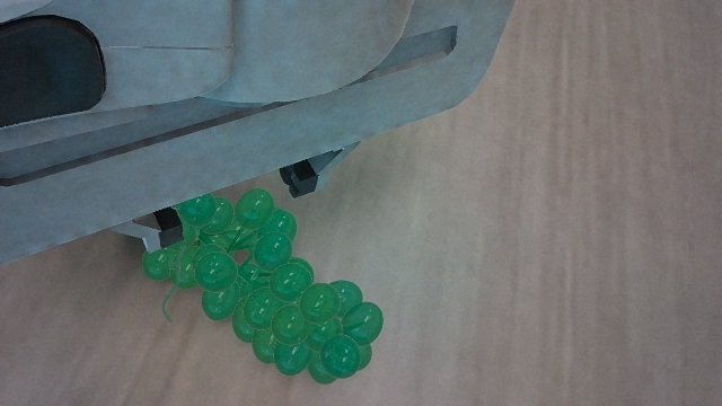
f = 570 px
Is point column 273, row 192 or is point column 539, row 33 the farther one from the camera?
=> Point column 539, row 33.
which one closer to camera, the green grapes located at column 290, row 318 or point column 416, row 166?
=> The green grapes located at column 290, row 318.
Check: point column 84, row 115 nearer than 0.05 metres to camera?
=> No.
From the camera's point of view, how much farther is point column 624, row 59 than point column 639, row 191?
=> 0.069 metres.
At what distance from the camera does point column 247, row 34 appear?
=> 0.108 metres.
